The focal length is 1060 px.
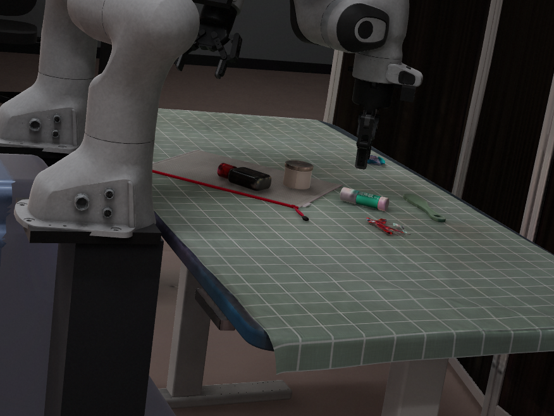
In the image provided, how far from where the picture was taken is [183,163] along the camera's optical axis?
7.090 ft

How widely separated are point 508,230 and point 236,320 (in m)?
0.77

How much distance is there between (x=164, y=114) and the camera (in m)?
2.61

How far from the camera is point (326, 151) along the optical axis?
2.46 m

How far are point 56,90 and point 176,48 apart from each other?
59.5cm

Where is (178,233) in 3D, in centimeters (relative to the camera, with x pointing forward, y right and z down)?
(172.8, -16.2, 4.2)

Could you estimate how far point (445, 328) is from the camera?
148.4 cm

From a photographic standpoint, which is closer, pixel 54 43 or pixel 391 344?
pixel 391 344

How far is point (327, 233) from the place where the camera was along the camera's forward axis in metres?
1.84

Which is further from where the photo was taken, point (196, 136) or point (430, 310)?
point (196, 136)

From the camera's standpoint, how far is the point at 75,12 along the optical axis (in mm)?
1648

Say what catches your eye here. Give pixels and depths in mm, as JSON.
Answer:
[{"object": "black bottle", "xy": [264, 179], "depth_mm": 2031}, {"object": "round container", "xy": [289, 179], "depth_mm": 2084}]

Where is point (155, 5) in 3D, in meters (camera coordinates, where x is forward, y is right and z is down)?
(1.527, -0.176, -0.292)

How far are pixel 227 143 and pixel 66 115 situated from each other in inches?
17.44

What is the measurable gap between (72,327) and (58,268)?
132mm

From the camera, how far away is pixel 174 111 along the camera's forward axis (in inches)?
105.15

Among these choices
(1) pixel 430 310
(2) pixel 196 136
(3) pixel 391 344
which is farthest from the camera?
(2) pixel 196 136

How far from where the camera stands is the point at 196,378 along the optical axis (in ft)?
8.88
